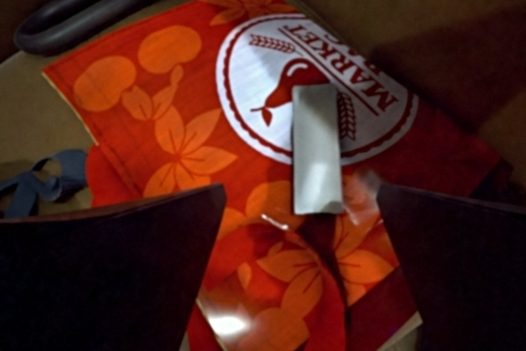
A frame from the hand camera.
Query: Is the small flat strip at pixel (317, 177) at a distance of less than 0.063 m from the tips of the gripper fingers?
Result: yes
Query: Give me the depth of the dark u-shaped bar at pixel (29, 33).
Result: approximately 0.255 m
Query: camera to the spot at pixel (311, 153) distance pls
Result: approximately 0.154 m
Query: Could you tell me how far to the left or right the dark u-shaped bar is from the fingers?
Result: left: 0.295 m
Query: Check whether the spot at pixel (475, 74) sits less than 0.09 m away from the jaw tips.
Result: no
